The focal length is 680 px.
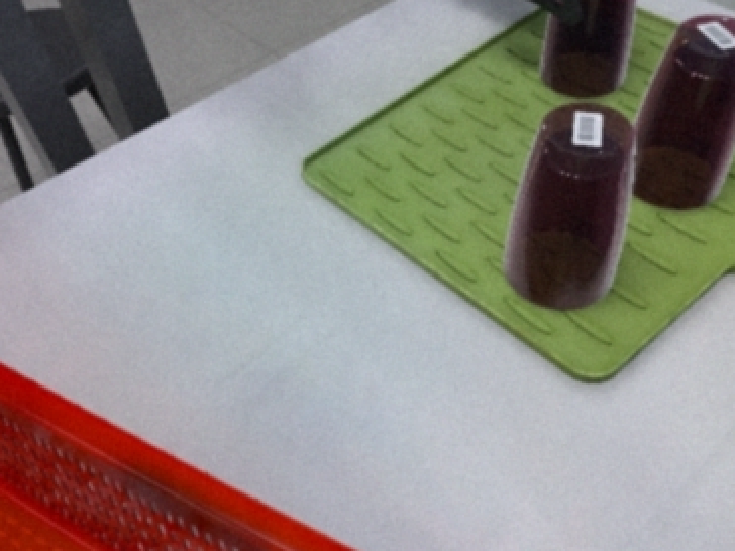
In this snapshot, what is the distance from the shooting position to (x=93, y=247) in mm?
534

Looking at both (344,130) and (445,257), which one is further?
(344,130)

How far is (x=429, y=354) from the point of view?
44.9 cm

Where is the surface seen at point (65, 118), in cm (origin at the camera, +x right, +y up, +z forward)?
(-31.1, 16.3, 70.4)

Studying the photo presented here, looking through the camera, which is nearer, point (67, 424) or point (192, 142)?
point (67, 424)

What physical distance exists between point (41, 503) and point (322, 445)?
16.0 centimetres

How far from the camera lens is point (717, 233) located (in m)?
0.496

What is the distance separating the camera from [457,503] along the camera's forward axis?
38.5 centimetres

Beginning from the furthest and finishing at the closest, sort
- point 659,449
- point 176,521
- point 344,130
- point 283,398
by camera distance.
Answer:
point 344,130 → point 283,398 → point 659,449 → point 176,521

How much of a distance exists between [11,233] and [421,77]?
0.385 m

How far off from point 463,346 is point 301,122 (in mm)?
279

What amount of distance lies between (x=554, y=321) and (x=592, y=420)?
0.241 ft

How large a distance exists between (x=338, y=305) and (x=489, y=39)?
34.8cm

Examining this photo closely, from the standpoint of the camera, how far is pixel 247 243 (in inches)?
20.67

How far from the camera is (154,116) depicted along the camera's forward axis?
0.773 metres

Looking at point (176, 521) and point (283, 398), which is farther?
point (283, 398)

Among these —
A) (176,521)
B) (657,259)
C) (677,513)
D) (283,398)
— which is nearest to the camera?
(176,521)

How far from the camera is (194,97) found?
192.2 centimetres

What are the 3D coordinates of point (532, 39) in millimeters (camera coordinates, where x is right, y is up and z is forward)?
(166, 238, 676)

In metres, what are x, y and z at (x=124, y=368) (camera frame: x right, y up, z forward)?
(-0.162, -0.062, 0.459)

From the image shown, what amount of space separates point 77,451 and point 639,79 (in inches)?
21.95

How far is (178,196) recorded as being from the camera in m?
0.564

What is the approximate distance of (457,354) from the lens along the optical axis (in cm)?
44.8
